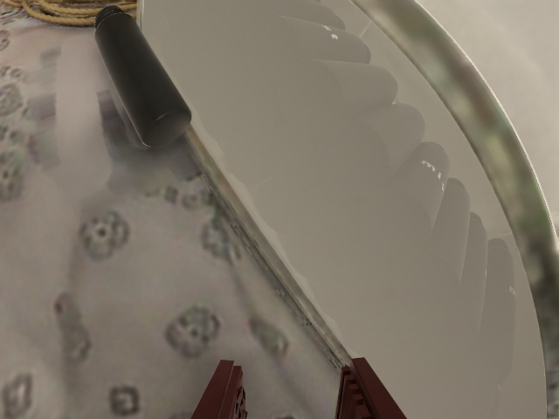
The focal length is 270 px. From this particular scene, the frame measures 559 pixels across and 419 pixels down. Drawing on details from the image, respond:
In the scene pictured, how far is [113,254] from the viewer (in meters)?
0.078

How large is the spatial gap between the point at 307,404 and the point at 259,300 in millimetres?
51

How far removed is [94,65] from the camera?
0.096 m

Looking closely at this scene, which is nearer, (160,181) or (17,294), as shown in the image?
(17,294)

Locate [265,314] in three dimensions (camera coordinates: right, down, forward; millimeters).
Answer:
(-5, 42, 102)

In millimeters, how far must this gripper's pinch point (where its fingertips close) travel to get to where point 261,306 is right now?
44

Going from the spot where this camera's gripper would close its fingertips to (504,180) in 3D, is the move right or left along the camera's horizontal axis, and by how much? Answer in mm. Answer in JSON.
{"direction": "right", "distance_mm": 31}

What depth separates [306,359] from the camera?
10.3cm

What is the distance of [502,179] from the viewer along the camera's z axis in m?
0.031

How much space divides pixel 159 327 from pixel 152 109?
76 mm

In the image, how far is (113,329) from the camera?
2.71 inches

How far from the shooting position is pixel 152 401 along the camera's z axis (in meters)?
0.065

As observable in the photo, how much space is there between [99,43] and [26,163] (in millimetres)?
65

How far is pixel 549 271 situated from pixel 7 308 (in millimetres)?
132

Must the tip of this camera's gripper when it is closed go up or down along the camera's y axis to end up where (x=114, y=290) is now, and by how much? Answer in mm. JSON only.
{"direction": "up", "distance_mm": 24}

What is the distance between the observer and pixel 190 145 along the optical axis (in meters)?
0.109

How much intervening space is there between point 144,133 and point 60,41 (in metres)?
0.090

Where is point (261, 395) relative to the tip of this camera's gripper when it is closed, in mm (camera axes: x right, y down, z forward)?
(-10, 21, 24)

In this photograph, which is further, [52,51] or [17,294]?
[52,51]

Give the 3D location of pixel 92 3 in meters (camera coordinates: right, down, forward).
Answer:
(-0.120, -0.132, 0.104)

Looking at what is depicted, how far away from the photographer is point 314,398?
0.094 metres

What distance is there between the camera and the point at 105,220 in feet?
0.264

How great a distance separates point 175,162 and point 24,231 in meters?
0.067

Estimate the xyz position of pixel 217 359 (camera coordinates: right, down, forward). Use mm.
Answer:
(-22, 54, 84)
